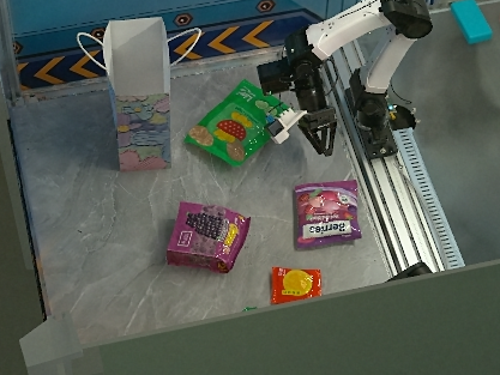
Query: Please report the distance between the lens and the purple candy bag at (333, 213).
[a] 3.4 m
[b] 5.3 m
Result: [a]
Query: Please report the distance between the lens and the purple snack bag at (192, 234).
[a] 5.7 m
[b] 3.3 m
[c] 17.3 m
[d] 10.0 m
Result: [b]
Query: Please report the distance between the lens and the light blue block at (463, 11).
[a] 3.8 m
[b] 6.3 m
[c] 2.3 m
Result: [a]
Query: Please report the distance between the lens and the floral paper bag at (142, 78).
[a] 1.8 m
[b] 3.6 m
[c] 2.5 m
Result: [b]
Query: Tell me if the purple candy bag at (333, 213) is wider than 0.055 m.
[a] No
[b] Yes
Result: [b]
Query: Does the purple snack bag at (192, 234) surpass 0.08 m in width?
[a] Yes
[b] No
Result: [a]
